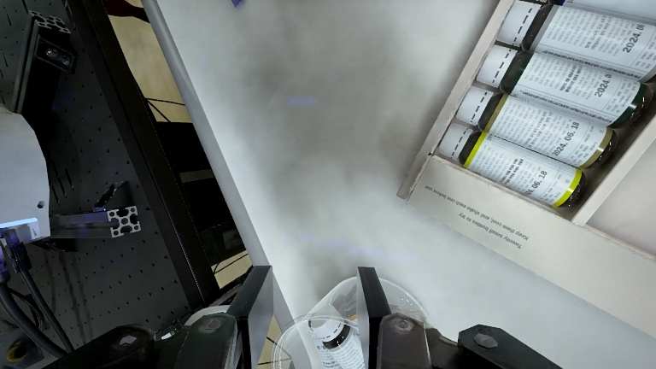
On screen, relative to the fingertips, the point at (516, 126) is higher.
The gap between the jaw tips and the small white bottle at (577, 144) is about 15.5 centimeters.
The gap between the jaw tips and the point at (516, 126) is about 14.3 centimeters.
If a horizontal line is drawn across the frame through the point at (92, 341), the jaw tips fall above it.
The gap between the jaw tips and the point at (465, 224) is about 11.2 centimeters.
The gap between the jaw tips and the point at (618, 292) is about 16.3 centimeters.
